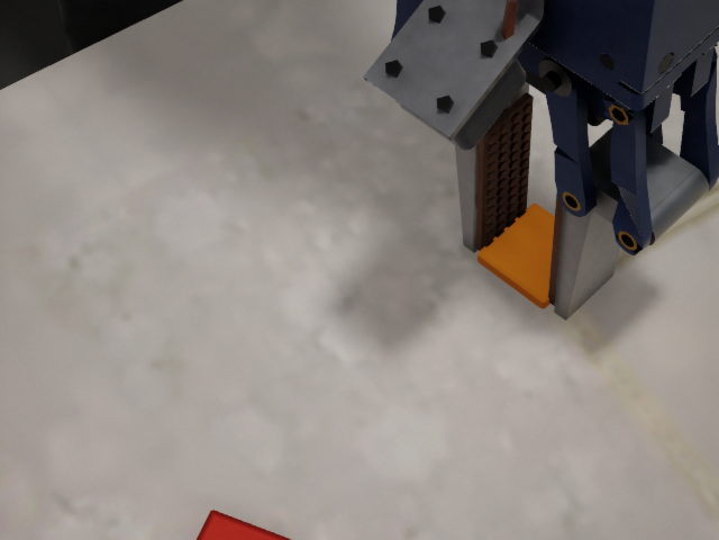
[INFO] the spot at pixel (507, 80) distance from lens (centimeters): 41
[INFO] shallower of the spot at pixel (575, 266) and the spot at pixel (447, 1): spot at pixel (447, 1)
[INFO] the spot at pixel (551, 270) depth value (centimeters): 50
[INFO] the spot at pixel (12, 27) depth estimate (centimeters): 109
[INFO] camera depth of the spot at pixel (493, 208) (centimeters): 51
